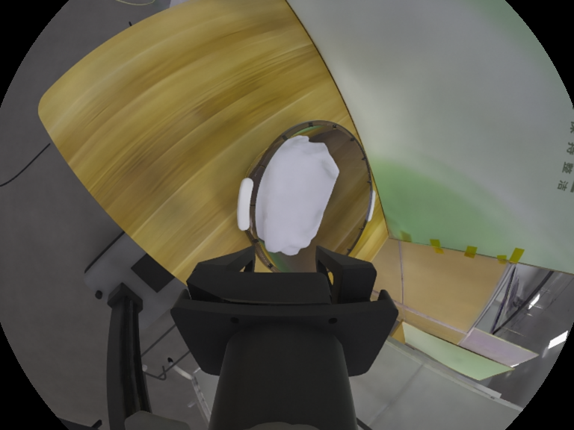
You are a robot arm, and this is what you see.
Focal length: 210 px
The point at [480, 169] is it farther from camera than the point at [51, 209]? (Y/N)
N

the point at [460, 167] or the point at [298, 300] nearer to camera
It looks like the point at [298, 300] is nearer.

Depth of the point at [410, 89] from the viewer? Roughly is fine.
The depth is 18 in.

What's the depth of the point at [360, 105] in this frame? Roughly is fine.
24 in.

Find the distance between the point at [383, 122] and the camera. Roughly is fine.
That's 24 in.

